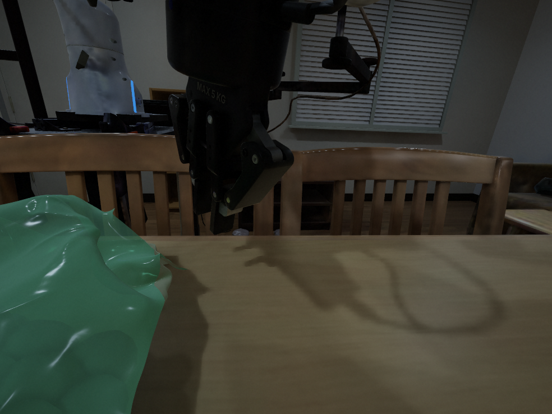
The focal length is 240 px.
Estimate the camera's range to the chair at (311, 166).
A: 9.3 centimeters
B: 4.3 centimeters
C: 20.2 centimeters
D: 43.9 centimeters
D

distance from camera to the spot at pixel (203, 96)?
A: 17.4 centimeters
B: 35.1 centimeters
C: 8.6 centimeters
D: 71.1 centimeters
A

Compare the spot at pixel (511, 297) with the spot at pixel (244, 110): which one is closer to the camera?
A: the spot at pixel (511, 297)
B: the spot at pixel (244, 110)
B

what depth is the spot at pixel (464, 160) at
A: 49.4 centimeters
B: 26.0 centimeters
A

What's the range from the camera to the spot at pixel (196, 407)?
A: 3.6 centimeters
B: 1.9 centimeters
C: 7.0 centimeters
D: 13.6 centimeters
D

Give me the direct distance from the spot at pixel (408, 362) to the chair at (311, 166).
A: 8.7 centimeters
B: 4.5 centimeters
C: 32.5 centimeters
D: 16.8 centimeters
C

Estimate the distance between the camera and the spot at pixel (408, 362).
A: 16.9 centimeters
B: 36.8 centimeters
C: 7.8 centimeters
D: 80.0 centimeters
A

